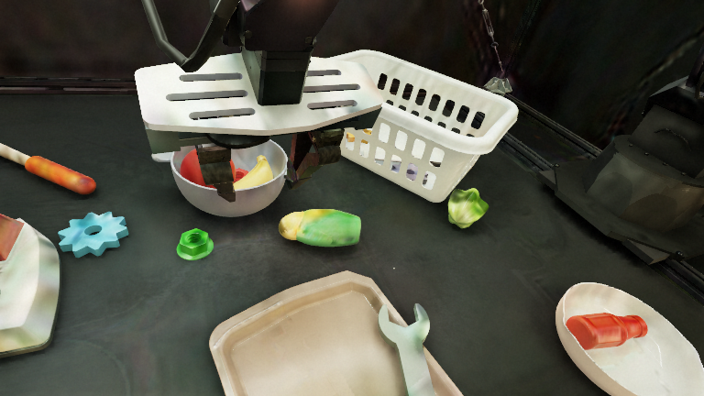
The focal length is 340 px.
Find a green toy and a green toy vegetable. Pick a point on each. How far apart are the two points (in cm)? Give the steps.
Green toy: at (203, 245), depth ≈ 32.6 cm
Green toy vegetable: at (311, 225), depth ≈ 34.6 cm
Gap in the image plane ≈ 10.1 cm
Depth gap = 34.6 - 32.6 = 2.0 cm
Straight-line distance = sqrt(gap in the image plane^2 + depth gap^2) = sqrt(10.1^2 + 2.0^2) = 10.3 cm
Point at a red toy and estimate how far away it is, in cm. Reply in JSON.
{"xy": [593, 336], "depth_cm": 29.8}
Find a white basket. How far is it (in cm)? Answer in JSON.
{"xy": [392, 131], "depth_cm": 43.0}
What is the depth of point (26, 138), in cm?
42.6
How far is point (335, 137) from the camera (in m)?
0.254
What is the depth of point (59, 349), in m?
0.247
